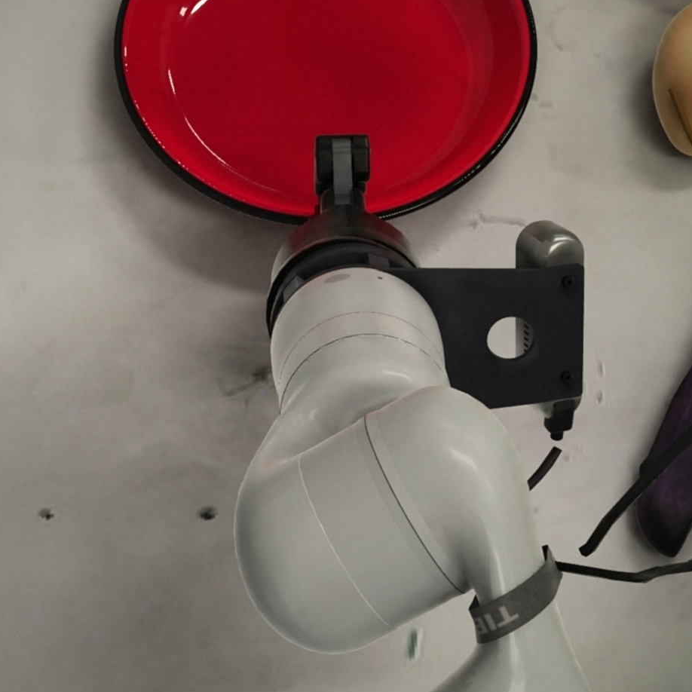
Tell me the distance from the viewpoint to pixel (494, 192). Use a full sentence. The distance from the camera to pixel (494, 192) is 100.8 cm.
In terms of depth, which comes first from the camera: pixel (50, 308) or pixel (395, 259)? Use a full sentence. Between pixel (50, 308) and pixel (395, 259), the one closer to the camera is pixel (395, 259).
Would pixel (246, 111) be farther from the viewpoint than pixel (533, 352)? True or false? true
